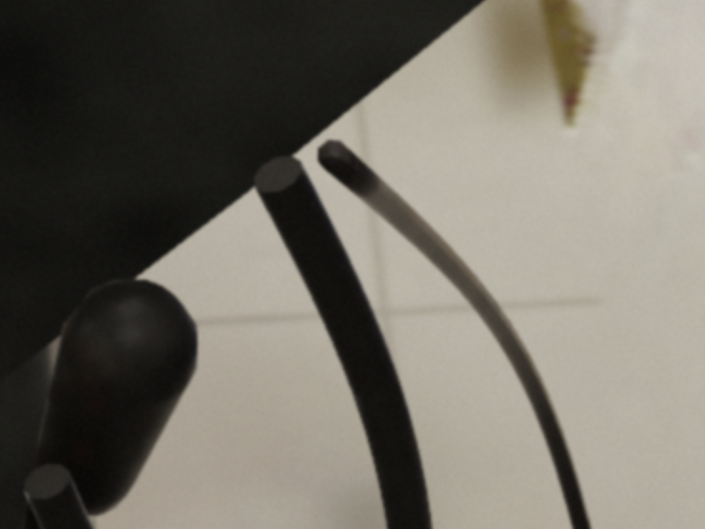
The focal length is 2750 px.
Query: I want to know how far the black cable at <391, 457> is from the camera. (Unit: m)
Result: 0.336 meters.
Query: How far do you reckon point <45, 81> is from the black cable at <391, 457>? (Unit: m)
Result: 0.065 meters.
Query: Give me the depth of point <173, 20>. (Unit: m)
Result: 0.346 meters.
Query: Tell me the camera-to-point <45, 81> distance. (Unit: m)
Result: 0.348 meters.
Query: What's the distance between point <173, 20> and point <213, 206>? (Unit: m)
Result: 0.032 meters.
